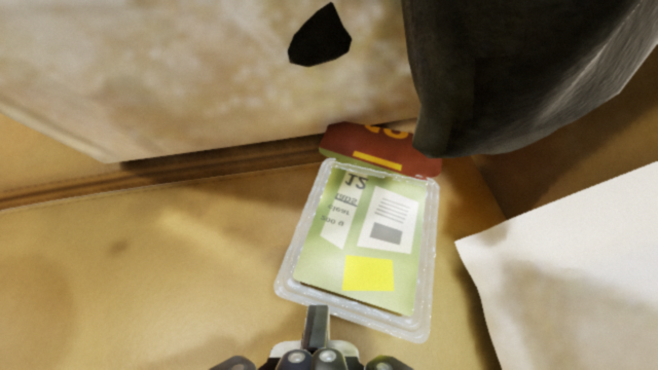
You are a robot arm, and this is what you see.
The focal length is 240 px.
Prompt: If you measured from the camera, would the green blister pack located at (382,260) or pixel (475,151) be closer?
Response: pixel (475,151)

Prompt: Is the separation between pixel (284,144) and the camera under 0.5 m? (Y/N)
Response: Y

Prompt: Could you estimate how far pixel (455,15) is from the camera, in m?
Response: 0.037

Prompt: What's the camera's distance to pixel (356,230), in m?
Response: 0.154

